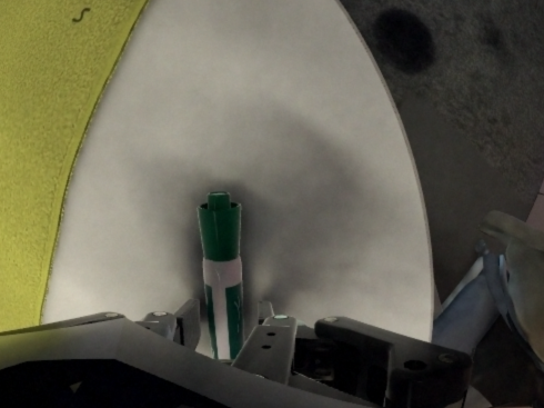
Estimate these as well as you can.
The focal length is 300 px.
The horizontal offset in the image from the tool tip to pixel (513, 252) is 39 cm to the right.
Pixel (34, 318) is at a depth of 15 cm.
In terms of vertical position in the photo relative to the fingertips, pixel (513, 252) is further up.
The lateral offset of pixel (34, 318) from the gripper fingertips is 13 cm to the left.
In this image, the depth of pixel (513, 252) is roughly 31 cm.
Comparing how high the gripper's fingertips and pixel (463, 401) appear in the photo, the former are higher.
